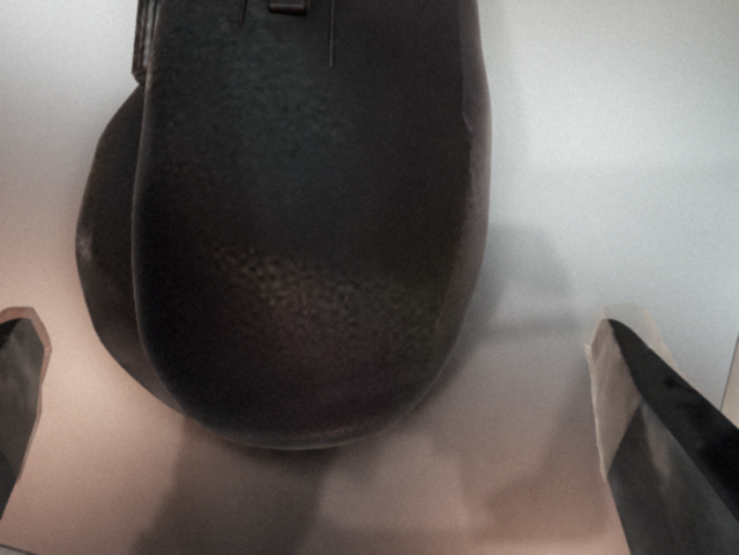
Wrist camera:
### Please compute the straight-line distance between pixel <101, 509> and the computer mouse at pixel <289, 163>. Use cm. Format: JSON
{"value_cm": 9.2}

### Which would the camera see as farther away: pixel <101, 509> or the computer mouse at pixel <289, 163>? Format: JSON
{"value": "pixel <101, 509>"}

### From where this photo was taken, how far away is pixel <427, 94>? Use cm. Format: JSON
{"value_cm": 10.6}

